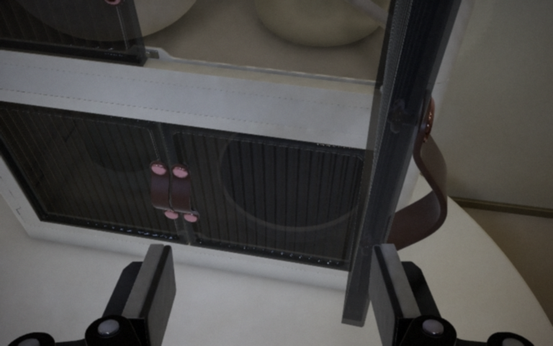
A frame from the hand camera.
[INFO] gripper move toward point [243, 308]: 38mm left; 299mm down; 321mm forward
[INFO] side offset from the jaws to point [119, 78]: 130mm left
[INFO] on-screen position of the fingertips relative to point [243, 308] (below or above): above
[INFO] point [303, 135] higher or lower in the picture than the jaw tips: higher
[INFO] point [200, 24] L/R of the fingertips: left
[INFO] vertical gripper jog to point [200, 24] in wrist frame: 22mm up
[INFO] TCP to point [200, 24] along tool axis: 379mm
